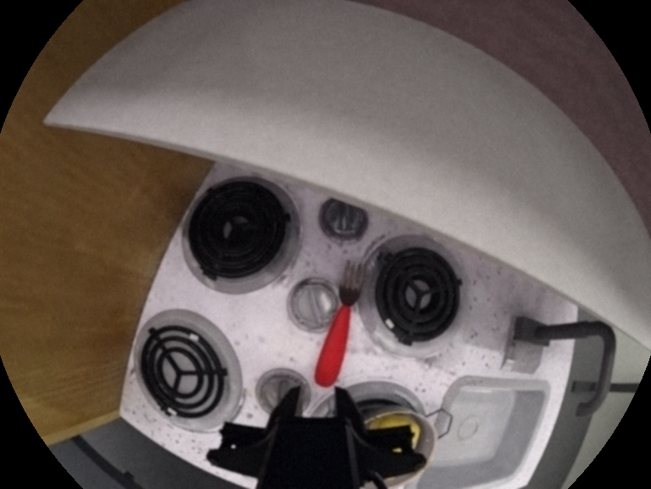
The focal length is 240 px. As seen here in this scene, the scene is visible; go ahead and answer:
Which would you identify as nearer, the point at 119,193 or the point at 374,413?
the point at 119,193

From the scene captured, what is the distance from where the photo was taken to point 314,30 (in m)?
0.066

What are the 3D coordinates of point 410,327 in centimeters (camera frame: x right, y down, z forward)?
(8.5, 8.2, 21.6)

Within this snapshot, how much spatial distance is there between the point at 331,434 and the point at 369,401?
0.159 metres

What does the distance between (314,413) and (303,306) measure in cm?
11.1

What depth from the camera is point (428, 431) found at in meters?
0.170

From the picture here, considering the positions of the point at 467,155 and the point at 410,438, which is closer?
the point at 467,155

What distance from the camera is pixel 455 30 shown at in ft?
0.268

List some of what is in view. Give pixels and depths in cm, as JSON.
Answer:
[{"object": "red handled utensil", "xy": [331, 350], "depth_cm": 20.2}, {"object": "knob", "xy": [319, 295], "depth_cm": 22.4}, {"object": "panel", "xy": [116, 412], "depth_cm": 15.3}]

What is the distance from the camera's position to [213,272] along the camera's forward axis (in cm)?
21.2

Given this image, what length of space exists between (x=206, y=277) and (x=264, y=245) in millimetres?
69

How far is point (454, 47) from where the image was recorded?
0.255 feet

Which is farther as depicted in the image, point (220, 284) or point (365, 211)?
point (365, 211)

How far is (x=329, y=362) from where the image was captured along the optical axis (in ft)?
0.652

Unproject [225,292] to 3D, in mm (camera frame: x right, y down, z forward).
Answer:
(-99, 48, 218)

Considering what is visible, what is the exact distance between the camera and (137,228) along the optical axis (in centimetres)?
17.1

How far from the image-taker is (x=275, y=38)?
0.062 metres

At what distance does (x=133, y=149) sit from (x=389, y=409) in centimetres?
31.2
